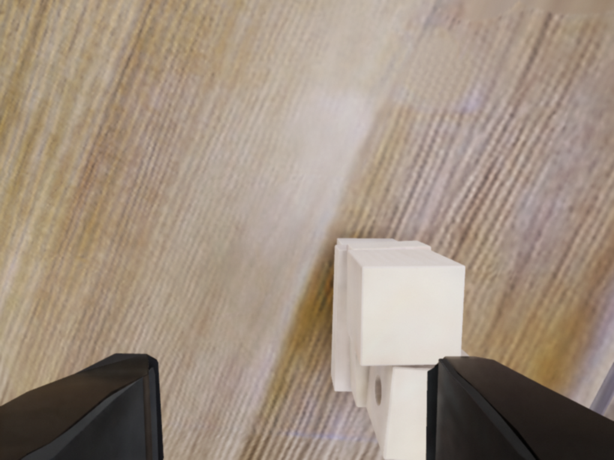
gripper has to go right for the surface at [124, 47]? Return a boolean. False
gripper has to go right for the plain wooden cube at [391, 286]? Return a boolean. True
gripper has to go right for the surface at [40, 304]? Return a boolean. False
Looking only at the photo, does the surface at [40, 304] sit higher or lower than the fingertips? Higher
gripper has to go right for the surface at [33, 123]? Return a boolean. False
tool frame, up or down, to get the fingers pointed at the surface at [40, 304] Down
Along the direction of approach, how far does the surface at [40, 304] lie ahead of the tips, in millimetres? 127 millimetres
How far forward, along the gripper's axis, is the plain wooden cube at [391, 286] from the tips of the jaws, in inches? 1.4 inches
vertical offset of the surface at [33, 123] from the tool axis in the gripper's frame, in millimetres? Up: 77 millimetres
